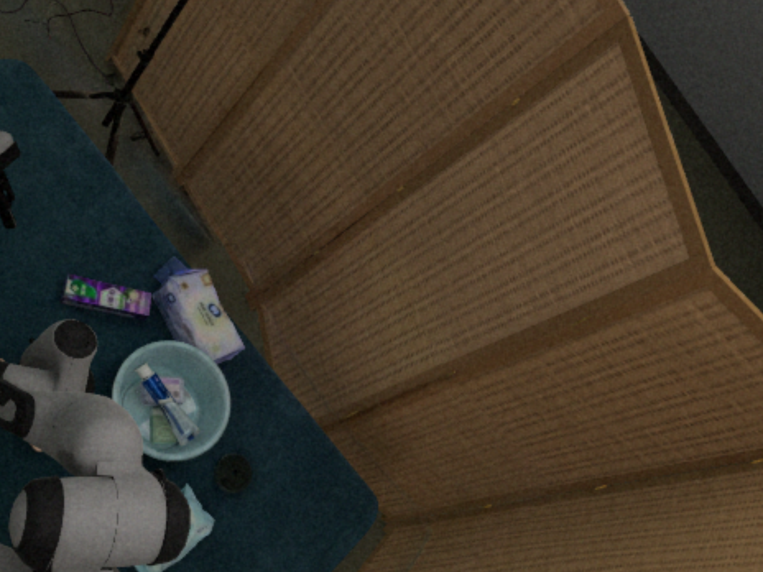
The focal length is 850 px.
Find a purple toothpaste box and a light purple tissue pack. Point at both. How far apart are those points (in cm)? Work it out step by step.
Purple toothpaste box: at (140, 306), depth ≈ 186.7 cm
Light purple tissue pack: at (194, 298), depth ≈ 190.0 cm
Difference in the image plane ≈ 11.4 cm
Depth difference = 190.0 - 186.7 = 3.3 cm
Total distance = sqrt(difference in the image plane^2 + depth difference^2) = sqrt(11.4^2 + 3.3^2) = 11.9 cm
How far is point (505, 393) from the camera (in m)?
2.06
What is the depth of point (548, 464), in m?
2.21
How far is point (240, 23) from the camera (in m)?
2.40
